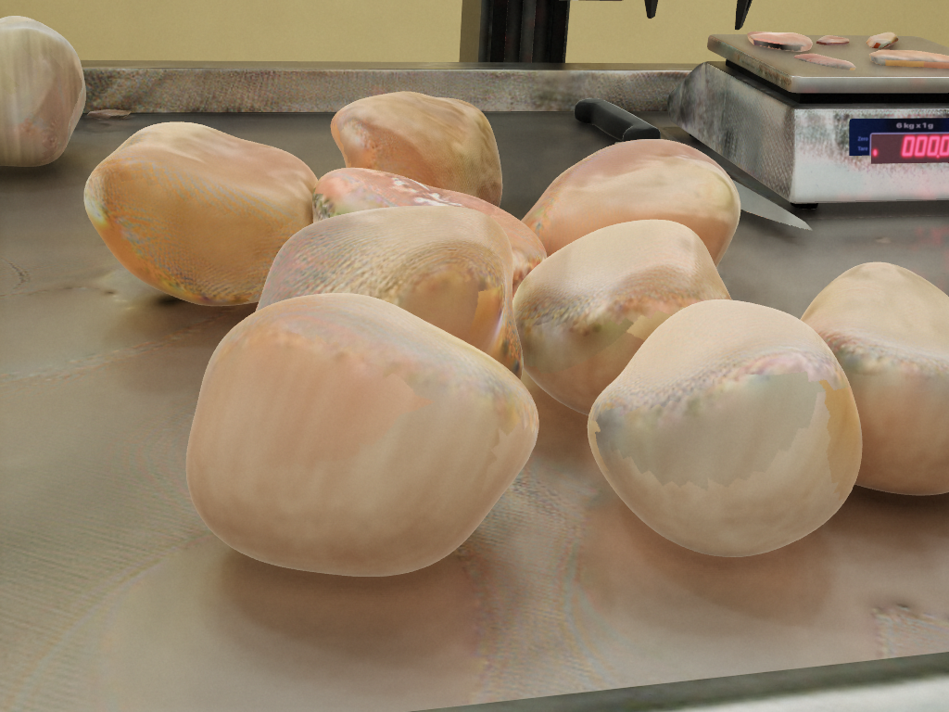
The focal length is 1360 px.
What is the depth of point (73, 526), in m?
0.62
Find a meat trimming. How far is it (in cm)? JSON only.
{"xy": [910, 57], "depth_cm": 116.9}
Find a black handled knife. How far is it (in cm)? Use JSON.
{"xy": [603, 118], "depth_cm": 132.7}
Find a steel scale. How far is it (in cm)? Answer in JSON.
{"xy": [878, 164], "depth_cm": 112.5}
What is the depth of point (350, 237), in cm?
73.1
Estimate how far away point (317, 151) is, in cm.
121.9
